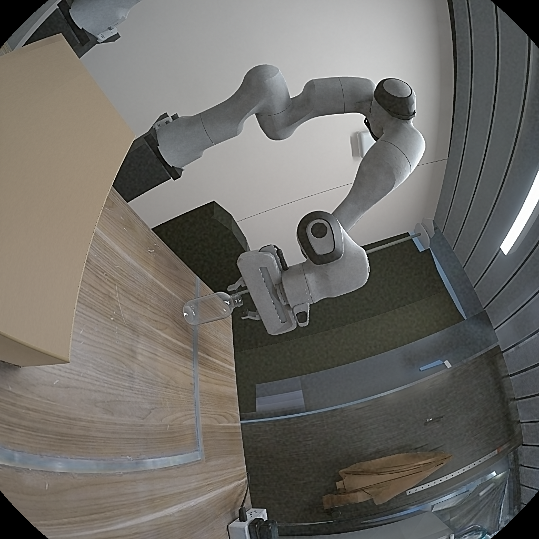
Operator: Do you know how wide the clear bottle is (cm)? No need to be exact.
Robot: 6 centimeters
Operator: real length of the clear bottle (cm)? No need to be exact.
Robot: 14 centimeters
Operator: Please tell me the depth of the clear bottle as seen from the camera. Give it in cm. No need to be exact.
Robot: 50 centimeters
